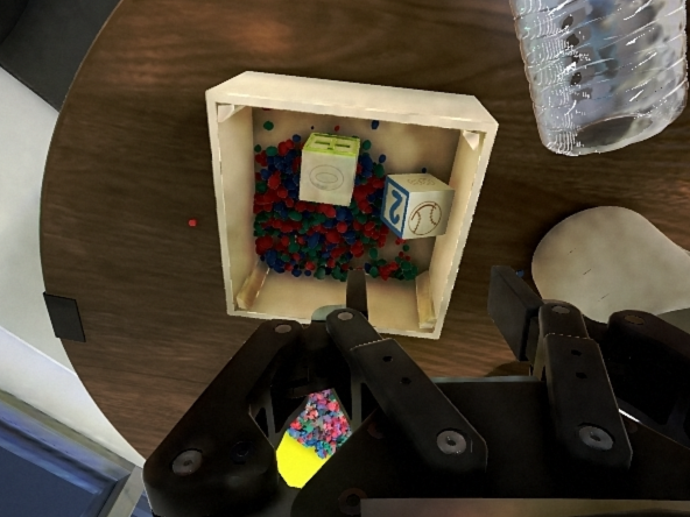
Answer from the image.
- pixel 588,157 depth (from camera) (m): 0.242
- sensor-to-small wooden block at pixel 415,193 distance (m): 0.218
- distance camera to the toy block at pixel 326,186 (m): 0.223
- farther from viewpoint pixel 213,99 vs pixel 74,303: pixel 74,303
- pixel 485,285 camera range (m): 0.299
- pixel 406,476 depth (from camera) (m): 0.074
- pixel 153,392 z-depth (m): 0.404
